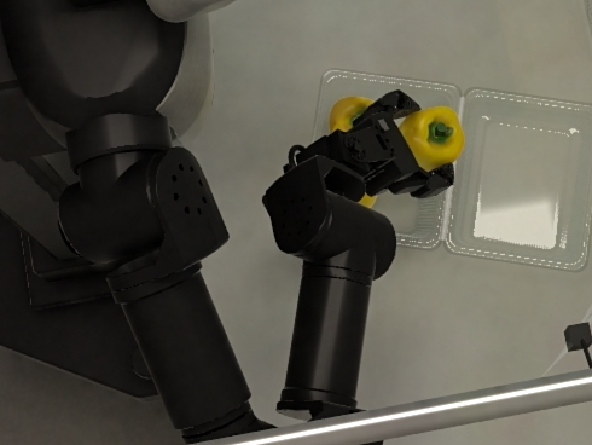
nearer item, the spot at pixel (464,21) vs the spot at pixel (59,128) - the spot at pixel (59,128)
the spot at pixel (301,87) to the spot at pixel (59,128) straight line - 0.6 meters
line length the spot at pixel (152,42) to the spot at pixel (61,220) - 0.2 meters
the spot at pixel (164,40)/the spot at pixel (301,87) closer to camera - the spot at pixel (164,40)
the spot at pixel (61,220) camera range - 1.7 meters
